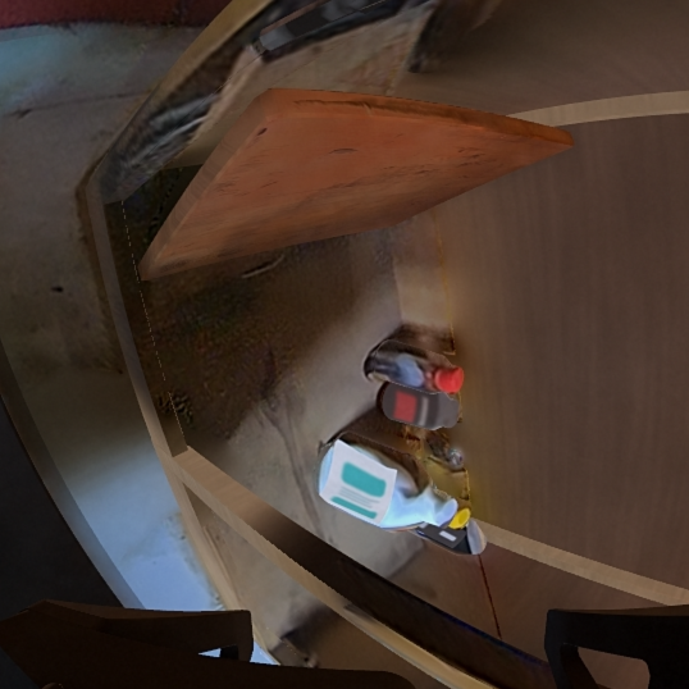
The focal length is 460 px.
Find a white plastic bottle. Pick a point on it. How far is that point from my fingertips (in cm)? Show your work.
Where the fingertips would meet: pixel (399, 637), depth ≈ 12.5 cm
White plastic bottle: pixel (347, 479), depth ≈ 63.0 cm
Ahead = object depth - fingertip depth = 63.0 - 12.5 = 50.5 cm
Right of the fingertips ≈ -6.7 cm
Down from the fingertips ≈ 7.2 cm
Distance = sqrt(ahead^2 + right^2 + down^2) = sqrt(50.5^2 + (-6.7)^2 + 7.2^2) = 51.4 cm
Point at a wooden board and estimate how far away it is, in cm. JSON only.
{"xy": [270, 200], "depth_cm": 36.0}
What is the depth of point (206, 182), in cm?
27.7
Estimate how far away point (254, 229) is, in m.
0.438
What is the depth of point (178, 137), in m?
0.248
